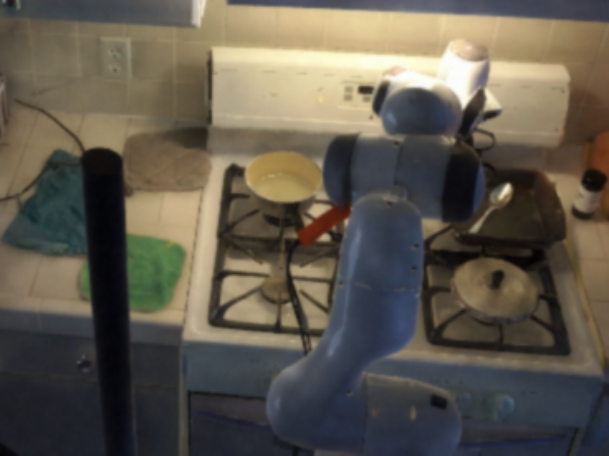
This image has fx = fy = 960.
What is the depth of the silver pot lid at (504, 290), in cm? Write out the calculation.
Physical size: about 15.8 cm
Endpoints: (452, 290), (537, 290)
Apparent size = 537 - 452 = 85 px
Distance = focal length * physical size / apparent size = 960 * 15.8 / 85 = 178.4 cm
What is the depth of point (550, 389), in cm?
171.1
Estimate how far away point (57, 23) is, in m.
2.147
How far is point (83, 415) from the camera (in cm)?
202.3
